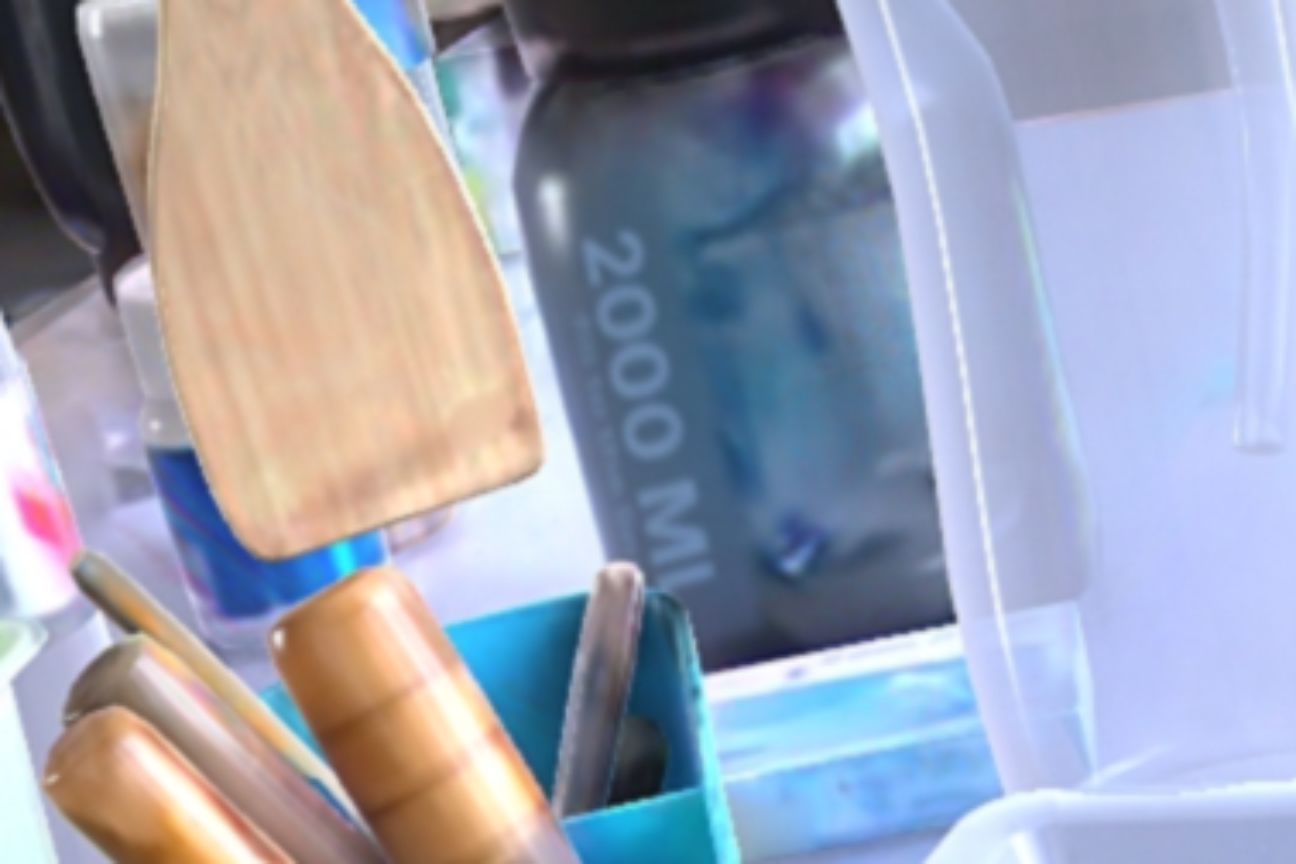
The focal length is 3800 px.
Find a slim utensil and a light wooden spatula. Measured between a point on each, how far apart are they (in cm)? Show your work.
Slim utensil: pixel (612, 594), depth ≈ 66.4 cm
Light wooden spatula: pixel (372, 248), depth ≈ 58.7 cm
Offset across the image ≈ 5.9 cm
Depth offset = 66.4 - 58.7 = 7.7 cm
Total distance = √(offset across the image² + depth offset²) = √(5.9² + 7.7²) = 9.7 cm
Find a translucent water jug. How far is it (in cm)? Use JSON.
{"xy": [1242, 509], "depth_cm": 76.0}
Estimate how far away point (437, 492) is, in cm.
60.2
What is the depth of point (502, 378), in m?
0.60
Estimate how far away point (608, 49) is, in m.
0.92
